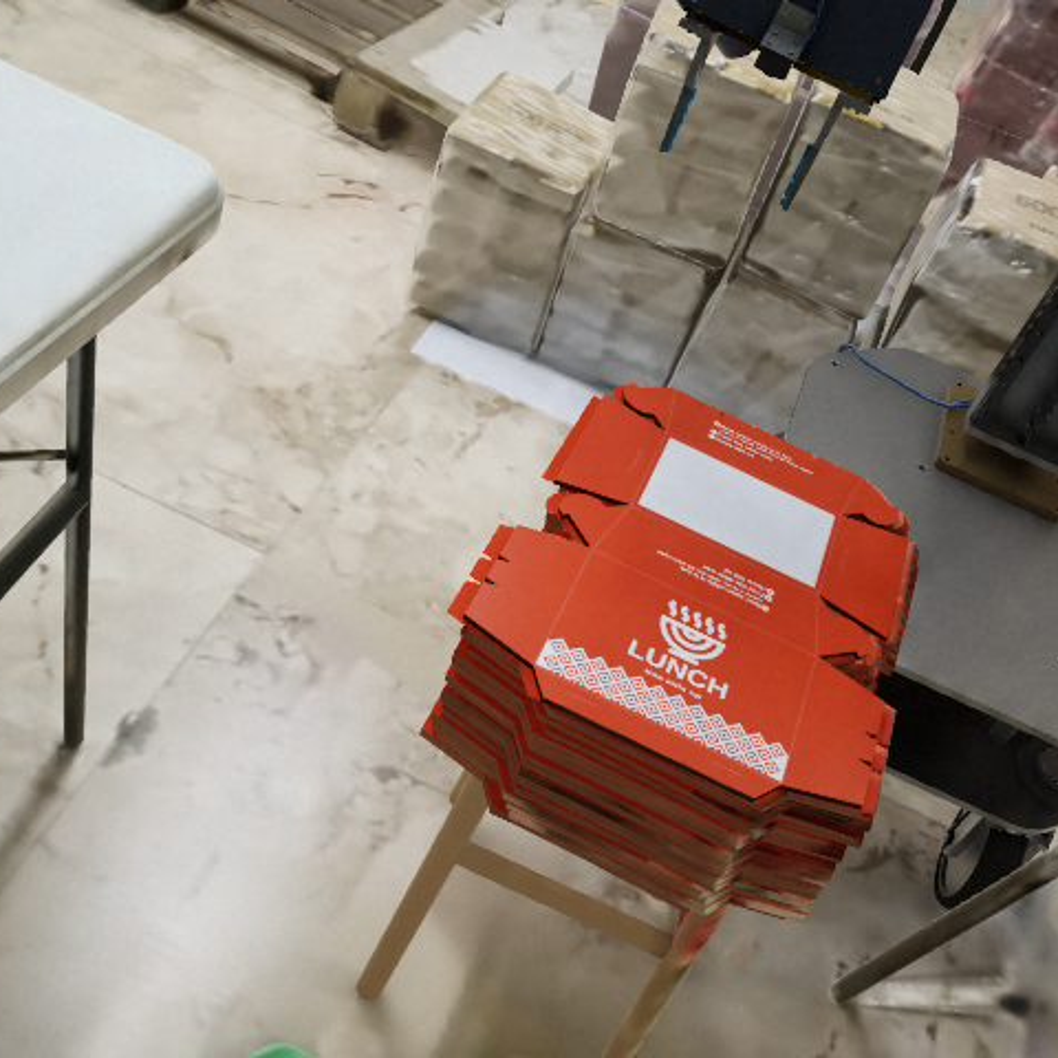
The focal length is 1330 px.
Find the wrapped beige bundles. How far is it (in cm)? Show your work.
Position in the image: (497, 223)
Opposite edges: (456, 328), (549, 90)
Size in the image = sqrt((549 - 456)**2 + (328 - 90)**2) = 256 px
Physical size ~ 40.6 cm
Distance from the camera = focal length * physical size / size in the image = 1330 * 40.6 / 256 = 210.9 cm
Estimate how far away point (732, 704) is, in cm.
98.2
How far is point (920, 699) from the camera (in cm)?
153.8
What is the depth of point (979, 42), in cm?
235.0
